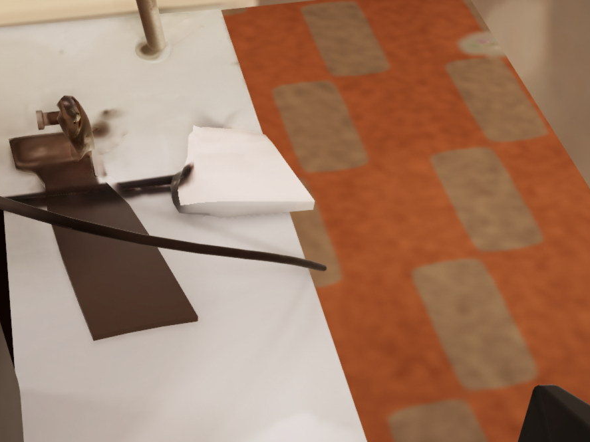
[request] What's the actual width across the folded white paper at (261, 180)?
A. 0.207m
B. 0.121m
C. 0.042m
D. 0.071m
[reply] D. 0.071m
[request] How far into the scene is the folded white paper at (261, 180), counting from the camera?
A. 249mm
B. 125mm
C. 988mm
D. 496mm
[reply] D. 496mm
